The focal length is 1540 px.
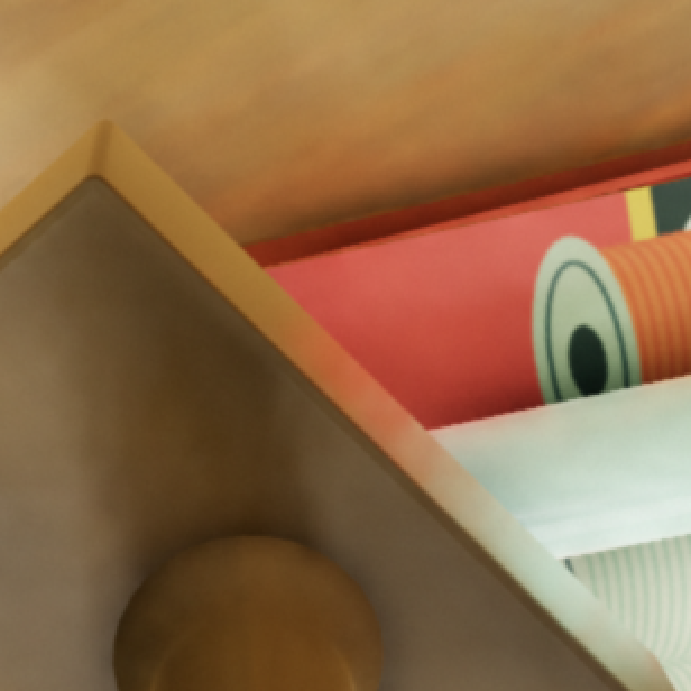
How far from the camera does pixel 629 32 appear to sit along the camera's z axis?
0.541ft

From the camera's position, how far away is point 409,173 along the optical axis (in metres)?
0.17

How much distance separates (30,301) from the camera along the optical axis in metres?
0.10

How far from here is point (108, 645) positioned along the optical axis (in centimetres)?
10.3

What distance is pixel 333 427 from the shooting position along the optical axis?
10.0 cm

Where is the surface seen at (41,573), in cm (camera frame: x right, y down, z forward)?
(-2.0, 1.5, 10.1)

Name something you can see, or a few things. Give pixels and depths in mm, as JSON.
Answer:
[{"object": "marker", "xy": [633, 436], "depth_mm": 150}]

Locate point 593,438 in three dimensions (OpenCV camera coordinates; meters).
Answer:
(0.023, 0.009, 0.150)

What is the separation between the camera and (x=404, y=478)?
102 mm

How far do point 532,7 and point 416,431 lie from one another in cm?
6.4

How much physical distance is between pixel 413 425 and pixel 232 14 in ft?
0.20

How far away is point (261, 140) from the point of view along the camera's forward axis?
16.4cm

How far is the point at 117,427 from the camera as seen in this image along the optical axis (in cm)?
9.8
